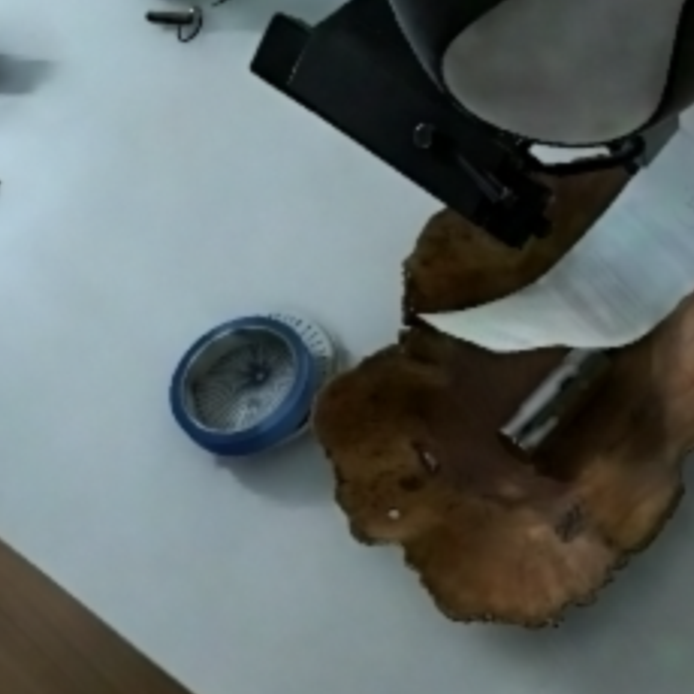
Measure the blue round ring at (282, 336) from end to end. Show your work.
Physical size ≈ 9.7 cm
Endpoints: (190, 440), (298, 332)
Size in pixels = √((298 - 190)² + (440 - 332)²) = 153 px
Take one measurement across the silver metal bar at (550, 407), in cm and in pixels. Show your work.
Physical size ≈ 8.3 cm
Endpoints: (509, 453), (602, 350)
Size in pixels = √((602 - 509)² + (453 - 350)²) = 139 px
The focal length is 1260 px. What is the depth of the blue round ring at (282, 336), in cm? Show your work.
Distance from the camera = focal length · physical size / size in pixels = 1260 · 9.7 / 153 = 79.9 cm
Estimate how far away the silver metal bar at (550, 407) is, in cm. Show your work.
Distance from the camera = focal length · physical size / size in pixels = 1260 · 8.3 / 139 = 75.2 cm
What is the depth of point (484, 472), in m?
0.75
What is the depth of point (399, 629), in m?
0.72
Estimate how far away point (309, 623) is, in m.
0.74
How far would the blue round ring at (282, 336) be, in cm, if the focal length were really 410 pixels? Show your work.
Distance from the camera = focal length · physical size / size in pixels = 410 · 9.7 / 153 = 26.0 cm
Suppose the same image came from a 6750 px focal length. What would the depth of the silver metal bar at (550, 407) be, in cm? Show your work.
Distance from the camera = focal length · physical size / size in pixels = 6750 · 8.3 / 139 = 403.1 cm
